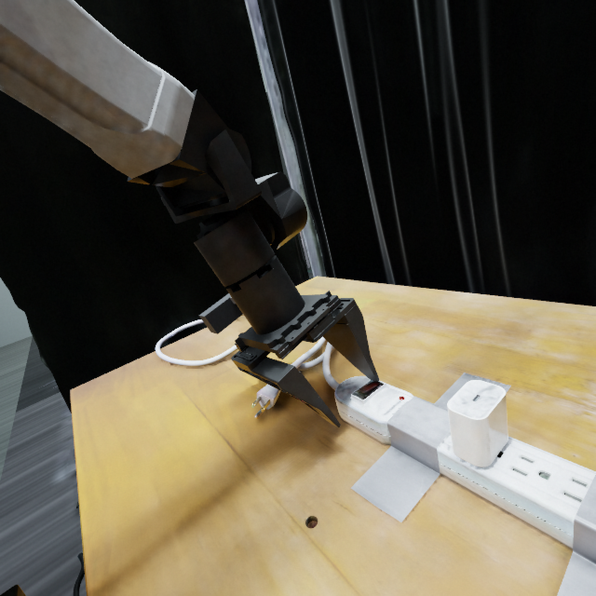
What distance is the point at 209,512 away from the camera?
0.923 feet

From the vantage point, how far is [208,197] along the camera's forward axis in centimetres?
26.4

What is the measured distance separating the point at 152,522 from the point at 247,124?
0.749 meters

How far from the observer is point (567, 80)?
0.400 meters

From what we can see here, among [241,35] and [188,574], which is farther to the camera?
[241,35]

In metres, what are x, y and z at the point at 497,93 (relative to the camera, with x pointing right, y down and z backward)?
(0.264, -0.270, -0.434)

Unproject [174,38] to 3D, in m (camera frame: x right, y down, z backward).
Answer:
(-0.254, -0.534, -0.676)

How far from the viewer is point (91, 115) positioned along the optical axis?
192 millimetres

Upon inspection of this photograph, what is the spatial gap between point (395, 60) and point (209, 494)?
707 mm

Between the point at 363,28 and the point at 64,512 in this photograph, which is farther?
the point at 64,512

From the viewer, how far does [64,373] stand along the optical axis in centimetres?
60.3

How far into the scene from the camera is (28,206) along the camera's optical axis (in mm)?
551

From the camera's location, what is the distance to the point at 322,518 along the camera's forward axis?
0.828 feet

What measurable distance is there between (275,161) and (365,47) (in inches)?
11.69

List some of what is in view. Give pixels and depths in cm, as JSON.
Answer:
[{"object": "white charging adapter", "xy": [481, 441], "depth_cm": 22.0}, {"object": "white power strip", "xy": [542, 502], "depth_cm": 20.0}, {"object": "duct tape", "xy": [426, 425], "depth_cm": 27.5}]

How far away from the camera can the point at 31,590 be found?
1051 mm

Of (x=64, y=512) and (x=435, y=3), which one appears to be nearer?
(x=435, y=3)

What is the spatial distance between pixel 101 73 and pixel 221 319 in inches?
9.42
